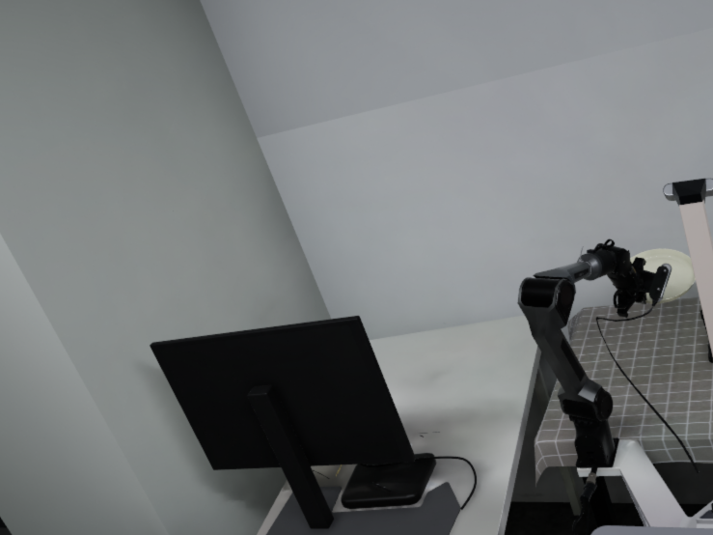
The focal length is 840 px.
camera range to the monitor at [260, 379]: 5.9 feet
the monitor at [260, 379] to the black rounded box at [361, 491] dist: 1.2 feet
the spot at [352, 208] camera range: 8.4 feet
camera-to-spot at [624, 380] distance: 6.6 feet
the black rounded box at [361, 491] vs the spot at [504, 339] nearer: The black rounded box at [361, 491]
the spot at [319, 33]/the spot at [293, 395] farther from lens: The spot at [319, 33]
